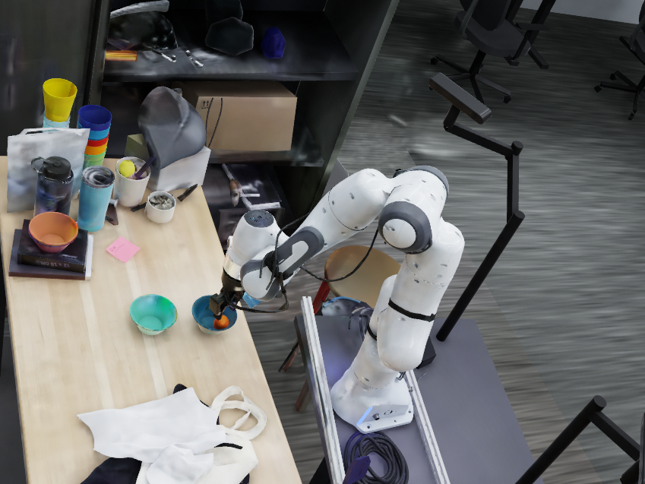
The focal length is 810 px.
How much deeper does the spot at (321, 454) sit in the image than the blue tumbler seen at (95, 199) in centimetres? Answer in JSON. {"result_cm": 102}
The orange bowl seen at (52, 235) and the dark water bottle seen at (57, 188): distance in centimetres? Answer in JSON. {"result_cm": 13}
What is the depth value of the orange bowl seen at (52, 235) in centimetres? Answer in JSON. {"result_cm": 214}
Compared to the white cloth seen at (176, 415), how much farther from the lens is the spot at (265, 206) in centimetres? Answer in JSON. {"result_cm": 141}
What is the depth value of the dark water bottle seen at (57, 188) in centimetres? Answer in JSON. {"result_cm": 211}
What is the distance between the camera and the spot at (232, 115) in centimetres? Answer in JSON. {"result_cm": 299}
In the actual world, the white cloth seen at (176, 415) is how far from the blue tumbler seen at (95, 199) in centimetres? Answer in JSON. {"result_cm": 67}
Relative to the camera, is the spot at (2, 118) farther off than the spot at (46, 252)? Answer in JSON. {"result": true}
